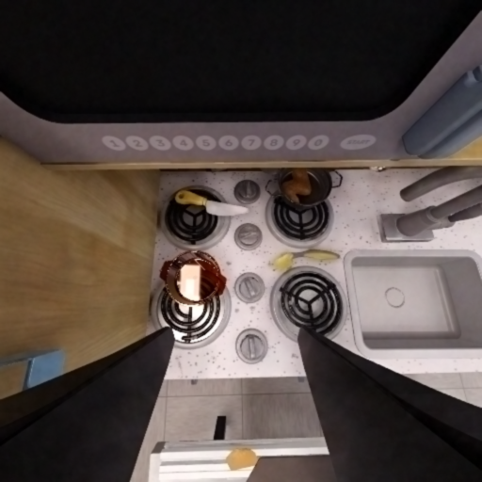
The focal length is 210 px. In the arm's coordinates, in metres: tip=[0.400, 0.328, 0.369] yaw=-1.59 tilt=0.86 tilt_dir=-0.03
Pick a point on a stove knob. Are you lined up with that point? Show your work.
Stove knob: at (249, 285)
Going straight down, the gripper lands at: (238, 309)
Offset right in the picture ≈ 0.018 m
Offset up in the picture ≈ 0.038 m
Picture right, in the arm's axes = (cos(yaw), sin(yaw)) = (cos(-1.59), sin(-1.59)) = (-0.019, -1.000)
Picture up, in the arm's axes = (-sin(yaw), cos(yaw)) = (1.000, -0.019)
Move = offset right × picture right + offset up × picture up = 0.018 × (-0.019, -1.000) + 0.038 × (1.000, -0.019) = (0.038, -0.019) m
Target = tip + move = (0.400, 0.328) + (0.038, -0.019) = (0.438, 0.309) m
Distance to move = √(0.038² + (-0.019)²) = 0.042 m
Lined up (within 0.02 m)? 0.042 ≥ 0.02, so no
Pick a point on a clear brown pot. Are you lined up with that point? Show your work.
Clear brown pot: at (182, 274)
Going straight down, the gripper lands at: (238, 309)
Offset right in the picture ≈ -0.096 m
Offset up in the picture ≈ 0.058 m
Picture right, in the arm's axes = (cos(yaw), sin(yaw)) = (cos(-1.59), sin(-1.59)) = (-0.019, -1.000)
Picture up, in the arm's axes = (-sin(yaw), cos(yaw)) = (1.000, -0.019)
Move = offset right × picture right + offset up × picture up = -0.096 × (-0.019, -1.000) + 0.058 × (1.000, -0.019) = (0.060, 0.095) m
Target = tip + move = (0.400, 0.328) + (0.060, 0.095) = (0.460, 0.423) m
Distance to move = √(0.060² + 0.095²) = 0.112 m
Lined up (within 0.02 m)? 0.112 ≥ 0.02, so no
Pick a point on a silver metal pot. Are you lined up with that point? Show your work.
Silver metal pot: at (319, 180)
Going straight down, the gripper lands at: (238, 309)
Offset right in the picture ≈ 0.159 m
Offset up in the picture ≈ 0.241 m
Picture right, in the arm's axes = (cos(yaw), sin(yaw)) = (cos(-1.59), sin(-1.59)) = (-0.019, -1.000)
Picture up, in the arm's axes = (-sin(yaw), cos(yaw)) = (1.000, -0.019)
Move = offset right × picture right + offset up × picture up = 0.159 × (-0.019, -1.000) + 0.241 × (1.000, -0.019) = (0.238, -0.164) m
Target = tip + move = (0.400, 0.328) + (0.238, -0.164) = (0.638, 0.164) m
Distance to move = √(0.238² + (-0.164)²) = 0.289 m
Lined up (within 0.02 m)? 0.289 ≥ 0.02, so no
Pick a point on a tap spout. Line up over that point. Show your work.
Tap spout: at (421, 189)
Going straight down, the gripper lands at: (238, 309)
Offset right in the picture ≈ 0.235 m
Offset up in the picture ≈ 0.152 m
Picture right, in the arm's axes = (cos(yaw), sin(yaw)) = (cos(-1.59), sin(-1.59)) = (-0.019, -1.000)
Picture up, in the arm's axes = (-sin(yaw), cos(yaw)) = (1.000, -0.019)
Move = offset right × picture right + offset up × picture up = 0.235 × (-0.019, -1.000) + 0.152 × (1.000, -0.019) = (0.148, -0.238) m
Target = tip + move = (0.400, 0.328) + (0.148, -0.238) = (0.548, 0.090) m
Distance to move = √(0.148² + (-0.238)²) = 0.280 m
Lined up before the move (within 0.02 m)? 0.280 ≥ 0.02, so no
